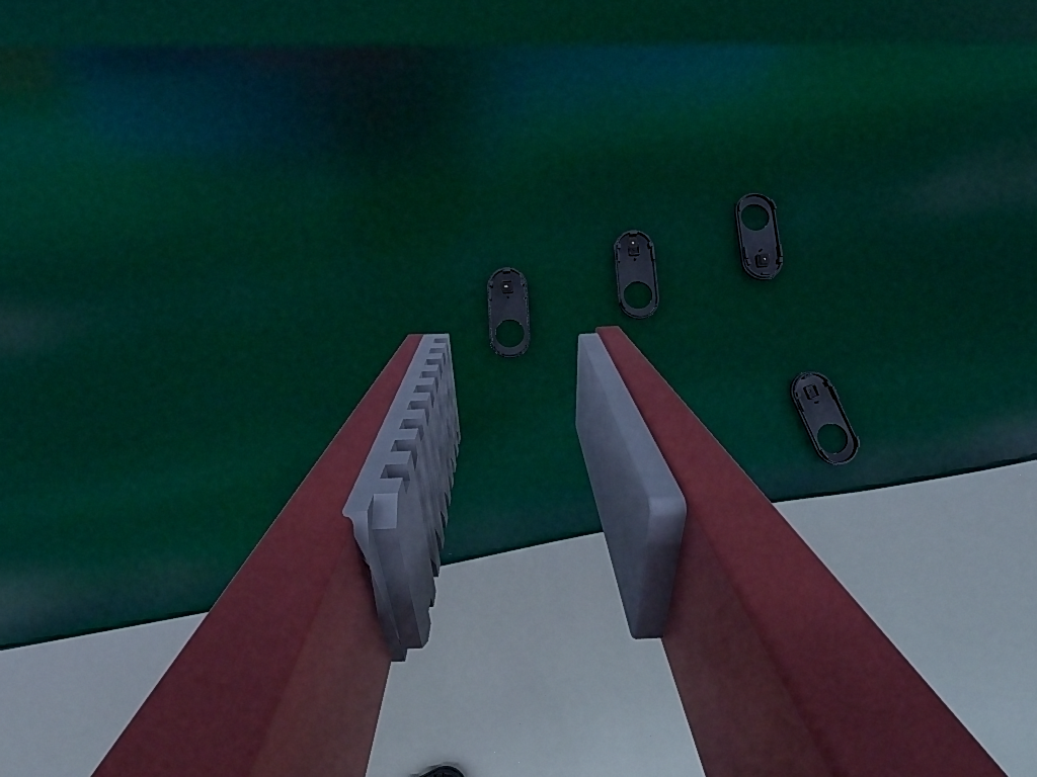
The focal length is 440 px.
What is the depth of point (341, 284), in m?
0.16
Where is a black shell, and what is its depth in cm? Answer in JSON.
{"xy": [516, 311], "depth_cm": 15.5}
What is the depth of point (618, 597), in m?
0.14
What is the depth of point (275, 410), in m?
0.15
